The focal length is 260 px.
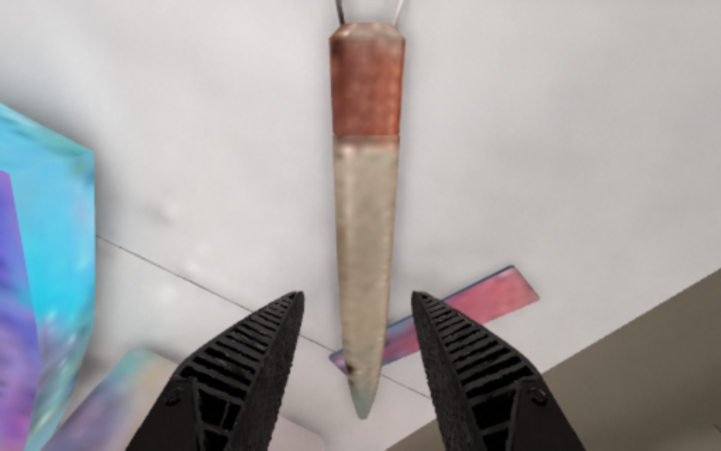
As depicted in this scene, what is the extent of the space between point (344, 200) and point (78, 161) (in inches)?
4.55

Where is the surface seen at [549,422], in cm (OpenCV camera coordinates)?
(4.7, 4.9, 6.6)

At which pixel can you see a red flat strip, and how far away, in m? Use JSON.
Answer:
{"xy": [494, 299], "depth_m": 0.153}

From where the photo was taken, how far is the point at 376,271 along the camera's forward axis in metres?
0.136

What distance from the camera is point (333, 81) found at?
0.100 meters

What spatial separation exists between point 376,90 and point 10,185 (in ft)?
0.449

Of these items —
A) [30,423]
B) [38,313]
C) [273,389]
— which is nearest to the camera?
[273,389]

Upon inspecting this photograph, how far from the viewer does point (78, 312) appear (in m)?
0.151

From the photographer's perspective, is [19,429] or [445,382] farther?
[19,429]

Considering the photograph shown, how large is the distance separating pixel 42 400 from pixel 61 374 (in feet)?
0.065

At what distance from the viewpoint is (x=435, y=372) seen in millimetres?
90

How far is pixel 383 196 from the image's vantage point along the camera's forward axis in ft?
0.388

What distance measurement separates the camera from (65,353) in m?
0.158

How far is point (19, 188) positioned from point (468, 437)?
17.0cm

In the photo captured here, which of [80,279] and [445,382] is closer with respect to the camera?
[445,382]

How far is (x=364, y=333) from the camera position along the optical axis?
0.511 feet

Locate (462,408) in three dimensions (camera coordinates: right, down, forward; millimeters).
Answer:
(27, 48, 69)

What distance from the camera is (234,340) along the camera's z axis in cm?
9.1
